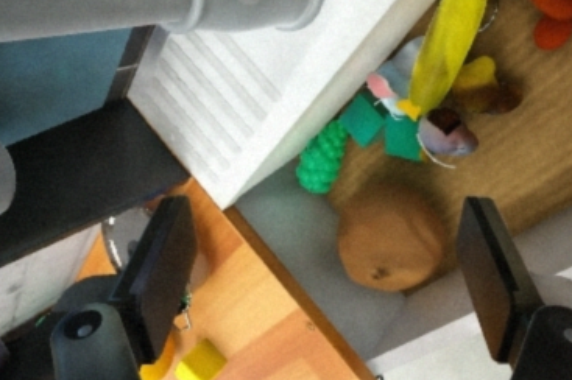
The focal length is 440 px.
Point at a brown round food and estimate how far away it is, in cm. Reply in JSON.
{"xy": [395, 235], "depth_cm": 29.8}
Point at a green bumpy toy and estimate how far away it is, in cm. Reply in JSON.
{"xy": [317, 159], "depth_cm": 35.2}
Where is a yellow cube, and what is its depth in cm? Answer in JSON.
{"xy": [206, 354], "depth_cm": 37.8}
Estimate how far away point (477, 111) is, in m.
0.268
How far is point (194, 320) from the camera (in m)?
0.392
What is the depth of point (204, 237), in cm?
33.6
